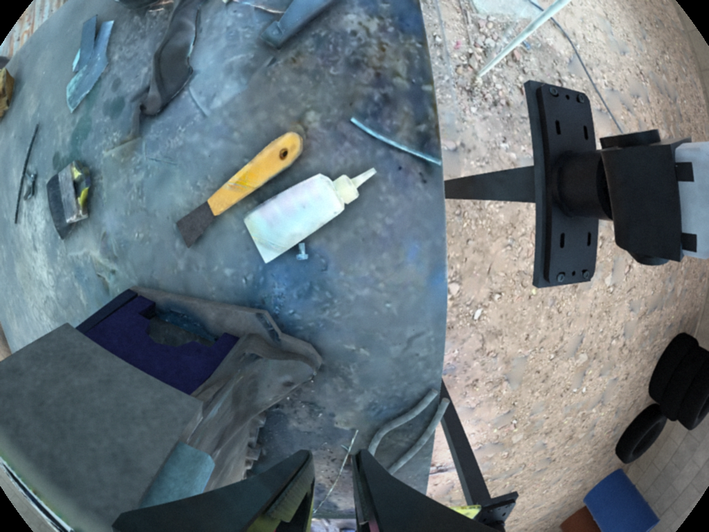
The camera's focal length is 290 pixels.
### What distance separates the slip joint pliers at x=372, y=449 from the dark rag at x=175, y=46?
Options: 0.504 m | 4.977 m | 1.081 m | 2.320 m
0.504 m

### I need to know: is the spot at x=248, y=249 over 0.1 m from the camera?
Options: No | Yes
Yes

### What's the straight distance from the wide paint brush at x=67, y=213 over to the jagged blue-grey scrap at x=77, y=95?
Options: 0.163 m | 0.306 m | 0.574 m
0.163 m

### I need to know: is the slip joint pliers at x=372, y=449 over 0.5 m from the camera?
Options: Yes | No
No

